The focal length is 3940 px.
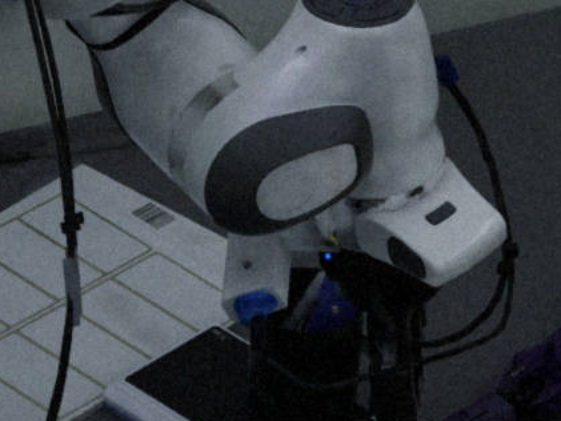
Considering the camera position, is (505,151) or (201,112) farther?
(505,151)

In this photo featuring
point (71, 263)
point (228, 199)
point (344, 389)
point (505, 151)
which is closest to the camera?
point (71, 263)

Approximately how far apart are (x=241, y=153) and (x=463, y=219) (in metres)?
0.170

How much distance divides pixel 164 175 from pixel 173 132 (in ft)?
2.415

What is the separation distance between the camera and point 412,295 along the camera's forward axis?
2534mm

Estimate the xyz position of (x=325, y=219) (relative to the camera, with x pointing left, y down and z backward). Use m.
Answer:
(-0.029, 0.006, -2.504)

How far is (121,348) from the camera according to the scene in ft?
9.706

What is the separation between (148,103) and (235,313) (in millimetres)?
151

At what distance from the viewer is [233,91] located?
2407 mm

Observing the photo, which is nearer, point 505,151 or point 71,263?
point 71,263

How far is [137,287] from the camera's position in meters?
3.024

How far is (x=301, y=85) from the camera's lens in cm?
240.0

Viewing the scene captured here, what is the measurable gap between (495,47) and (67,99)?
384mm

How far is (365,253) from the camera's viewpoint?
2.518m

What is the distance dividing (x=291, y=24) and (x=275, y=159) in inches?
3.49

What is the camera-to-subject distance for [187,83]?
242.9 cm

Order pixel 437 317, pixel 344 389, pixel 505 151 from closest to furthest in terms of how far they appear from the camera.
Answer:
1. pixel 344 389
2. pixel 437 317
3. pixel 505 151

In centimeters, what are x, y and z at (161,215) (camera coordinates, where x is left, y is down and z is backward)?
(9.3, 0.4, -310.8)

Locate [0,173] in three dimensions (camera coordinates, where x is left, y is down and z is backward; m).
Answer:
(0.223, -0.029, -3.147)

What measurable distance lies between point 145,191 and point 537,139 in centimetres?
33.5

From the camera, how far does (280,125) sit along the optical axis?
7.844 feet

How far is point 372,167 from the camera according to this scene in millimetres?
2448
